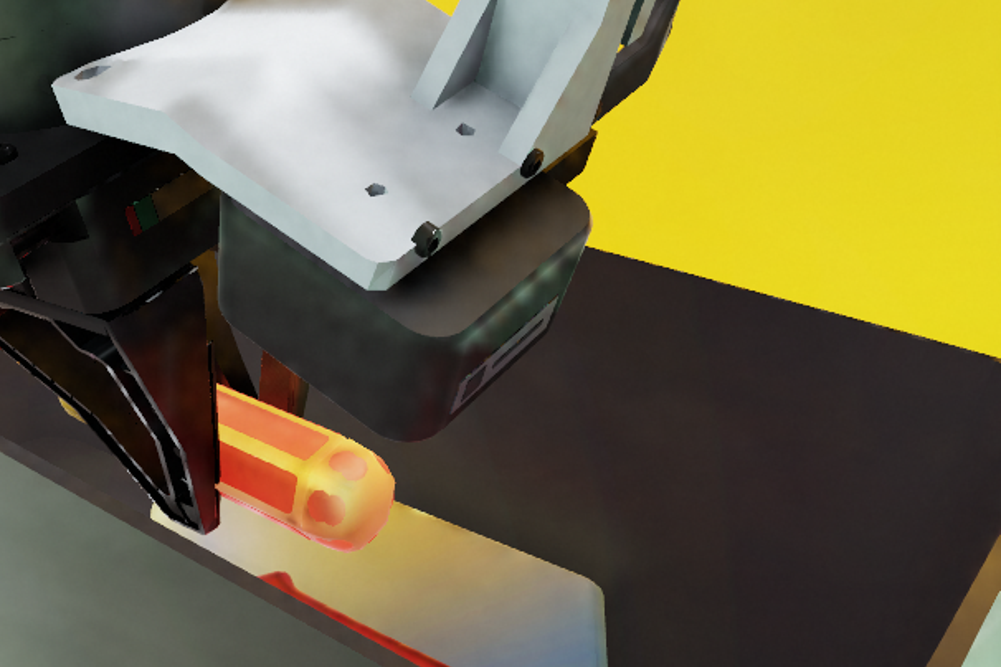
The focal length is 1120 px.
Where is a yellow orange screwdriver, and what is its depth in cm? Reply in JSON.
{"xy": [278, 459], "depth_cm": 23.3}
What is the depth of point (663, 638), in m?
0.27
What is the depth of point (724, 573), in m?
0.26
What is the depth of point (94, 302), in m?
0.18
